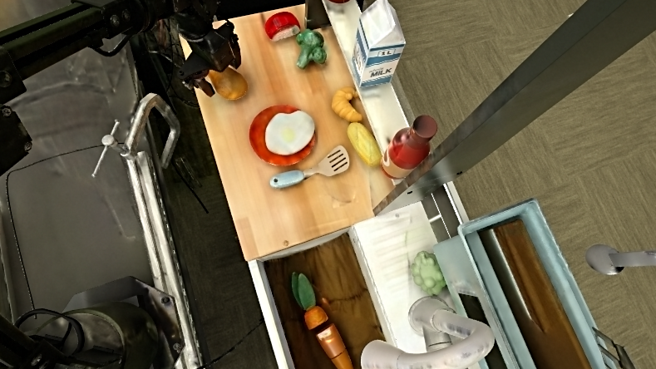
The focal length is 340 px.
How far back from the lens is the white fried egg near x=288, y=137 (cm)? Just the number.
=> 51.8
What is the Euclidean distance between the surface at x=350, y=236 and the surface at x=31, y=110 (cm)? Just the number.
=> 51.1
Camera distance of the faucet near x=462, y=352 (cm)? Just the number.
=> 26.2
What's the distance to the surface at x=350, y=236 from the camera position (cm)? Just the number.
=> 55.7
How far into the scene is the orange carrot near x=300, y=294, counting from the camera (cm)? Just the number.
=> 56.5
